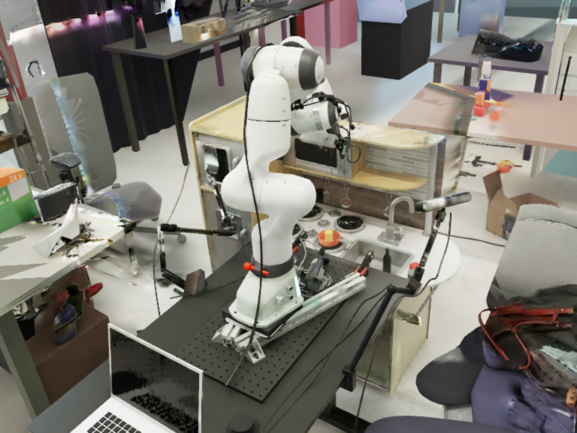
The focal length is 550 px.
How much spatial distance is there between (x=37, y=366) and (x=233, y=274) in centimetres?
82.5

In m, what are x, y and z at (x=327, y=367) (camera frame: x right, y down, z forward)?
(0.102, 0.397, 1.464)

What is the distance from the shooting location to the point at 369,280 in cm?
176.9

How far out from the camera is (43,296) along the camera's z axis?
2.170 m

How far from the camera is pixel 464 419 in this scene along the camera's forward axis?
1.585 m

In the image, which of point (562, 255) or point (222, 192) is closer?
point (222, 192)

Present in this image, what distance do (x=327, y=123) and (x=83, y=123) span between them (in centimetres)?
182.3

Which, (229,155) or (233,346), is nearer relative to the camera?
(233,346)

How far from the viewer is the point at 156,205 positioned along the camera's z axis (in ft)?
10.326

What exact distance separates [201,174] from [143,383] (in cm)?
112.3

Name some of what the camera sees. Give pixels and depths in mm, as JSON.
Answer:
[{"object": "chair", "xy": [80, 134], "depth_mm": 3074}, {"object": "bag", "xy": [549, 334], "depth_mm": 1507}]

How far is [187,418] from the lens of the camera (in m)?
1.245

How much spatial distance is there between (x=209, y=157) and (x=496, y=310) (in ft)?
3.257

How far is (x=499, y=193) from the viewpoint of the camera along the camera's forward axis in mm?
3102

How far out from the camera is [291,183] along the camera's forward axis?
1.397 metres

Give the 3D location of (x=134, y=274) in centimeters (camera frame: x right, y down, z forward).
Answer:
(-84.7, 32.1, 306.1)

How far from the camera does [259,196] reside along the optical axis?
1.411 m

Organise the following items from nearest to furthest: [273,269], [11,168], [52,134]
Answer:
1. [273,269]
2. [11,168]
3. [52,134]
